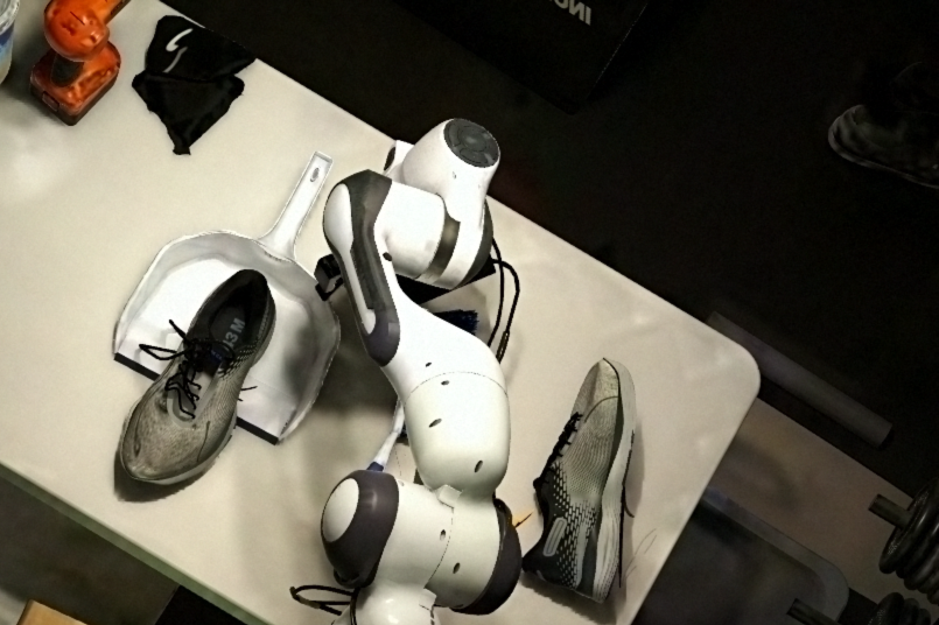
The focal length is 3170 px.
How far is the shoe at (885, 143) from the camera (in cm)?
498.1
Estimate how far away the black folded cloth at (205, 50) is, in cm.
385.8
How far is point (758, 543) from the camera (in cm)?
448.1
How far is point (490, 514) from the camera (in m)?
3.263
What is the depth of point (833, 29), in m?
5.004
